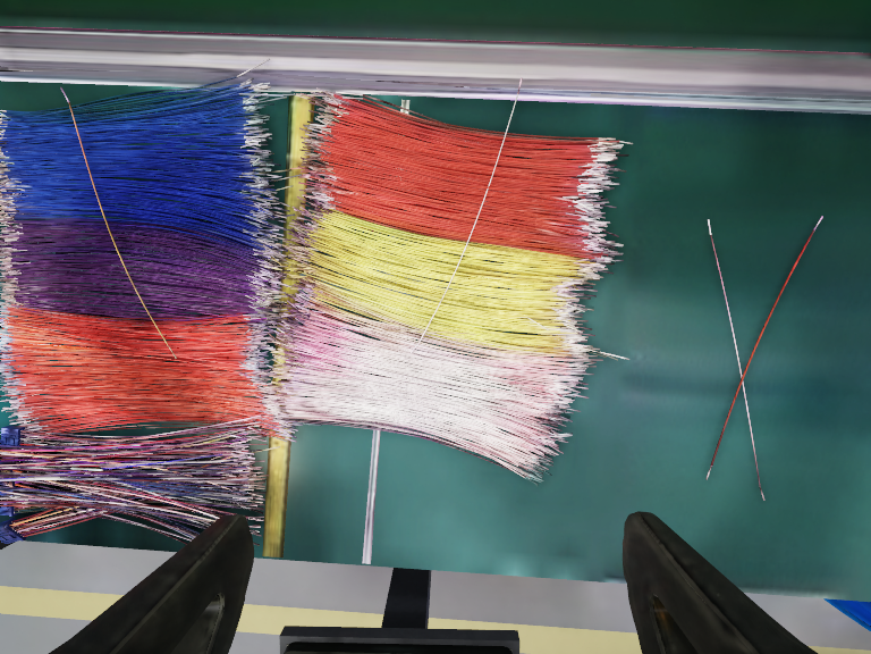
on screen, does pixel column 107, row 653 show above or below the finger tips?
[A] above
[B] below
B
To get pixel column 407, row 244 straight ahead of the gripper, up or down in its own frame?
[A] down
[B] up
A
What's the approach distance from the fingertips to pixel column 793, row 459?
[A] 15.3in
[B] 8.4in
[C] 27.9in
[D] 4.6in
B
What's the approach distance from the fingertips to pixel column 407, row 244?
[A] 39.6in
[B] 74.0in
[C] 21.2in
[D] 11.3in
D
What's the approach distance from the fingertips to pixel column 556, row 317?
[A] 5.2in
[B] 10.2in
B
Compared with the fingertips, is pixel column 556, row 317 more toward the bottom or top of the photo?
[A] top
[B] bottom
A
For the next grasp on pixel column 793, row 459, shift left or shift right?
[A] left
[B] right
B
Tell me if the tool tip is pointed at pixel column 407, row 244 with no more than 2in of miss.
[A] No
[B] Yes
B
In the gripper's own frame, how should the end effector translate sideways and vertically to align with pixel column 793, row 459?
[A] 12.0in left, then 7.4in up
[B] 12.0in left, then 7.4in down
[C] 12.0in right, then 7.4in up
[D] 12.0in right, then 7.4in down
D
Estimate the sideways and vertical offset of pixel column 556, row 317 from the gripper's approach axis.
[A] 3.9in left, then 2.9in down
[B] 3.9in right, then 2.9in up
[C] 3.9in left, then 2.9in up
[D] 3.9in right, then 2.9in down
D
